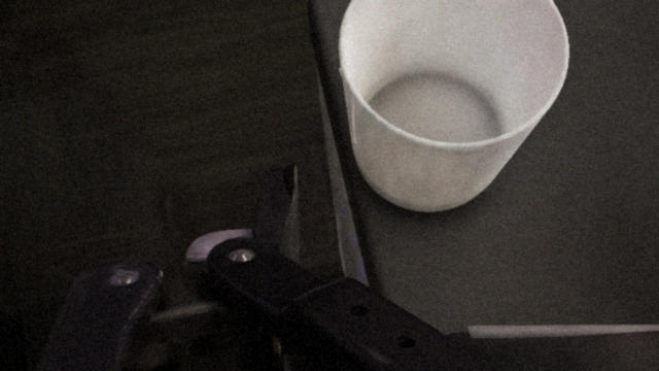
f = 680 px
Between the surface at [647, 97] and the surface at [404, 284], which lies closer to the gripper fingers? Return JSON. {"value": "surface at [404, 284]"}
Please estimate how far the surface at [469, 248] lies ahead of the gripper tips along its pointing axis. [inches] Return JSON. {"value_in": 3.5}
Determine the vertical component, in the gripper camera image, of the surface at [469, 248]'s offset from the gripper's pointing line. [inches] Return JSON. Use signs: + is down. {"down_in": 2.9}
